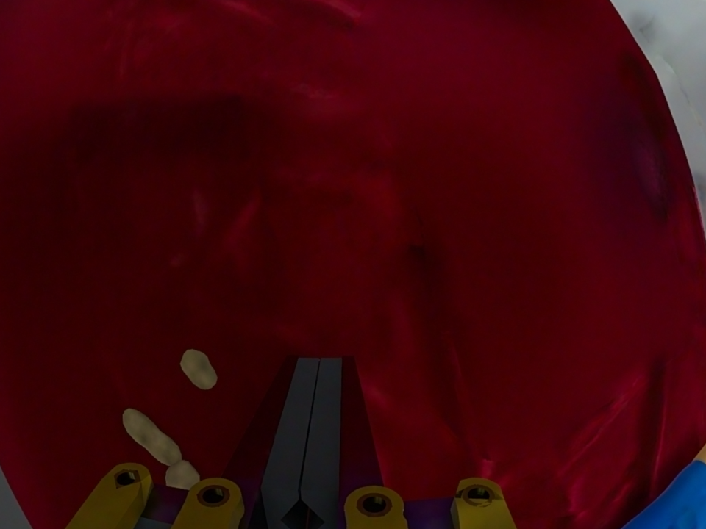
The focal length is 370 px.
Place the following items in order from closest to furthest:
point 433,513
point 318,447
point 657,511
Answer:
1. point 433,513
2. point 318,447
3. point 657,511

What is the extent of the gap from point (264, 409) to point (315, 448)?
0.070 feet

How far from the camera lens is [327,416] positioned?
90 millimetres

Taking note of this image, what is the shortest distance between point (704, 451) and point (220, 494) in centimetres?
35.0

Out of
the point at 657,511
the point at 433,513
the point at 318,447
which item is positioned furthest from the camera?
the point at 657,511

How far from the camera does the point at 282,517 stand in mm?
63

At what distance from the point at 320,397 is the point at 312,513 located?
1.35 inches

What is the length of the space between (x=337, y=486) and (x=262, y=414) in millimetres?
33

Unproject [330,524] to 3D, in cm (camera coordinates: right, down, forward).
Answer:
(-0.4, 5.5, 6.4)

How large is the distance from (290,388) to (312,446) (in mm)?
30

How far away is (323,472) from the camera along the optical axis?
0.068 meters

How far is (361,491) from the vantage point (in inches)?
2.20

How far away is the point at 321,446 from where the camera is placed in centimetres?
7.7

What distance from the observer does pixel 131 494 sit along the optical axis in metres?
0.048

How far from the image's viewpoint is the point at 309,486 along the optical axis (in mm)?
63

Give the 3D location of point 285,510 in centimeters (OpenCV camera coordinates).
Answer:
(-1.4, 5.1, 6.3)

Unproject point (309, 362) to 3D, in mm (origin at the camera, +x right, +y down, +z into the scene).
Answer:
(-15, 34, 124)

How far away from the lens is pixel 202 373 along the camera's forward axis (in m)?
0.183

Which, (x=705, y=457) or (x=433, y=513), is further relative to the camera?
(x=705, y=457)

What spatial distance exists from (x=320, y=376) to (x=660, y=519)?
11.36 inches

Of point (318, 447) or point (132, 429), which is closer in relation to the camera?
point (318, 447)

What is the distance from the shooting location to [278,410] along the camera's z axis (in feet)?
0.298

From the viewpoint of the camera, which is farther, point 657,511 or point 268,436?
point 657,511
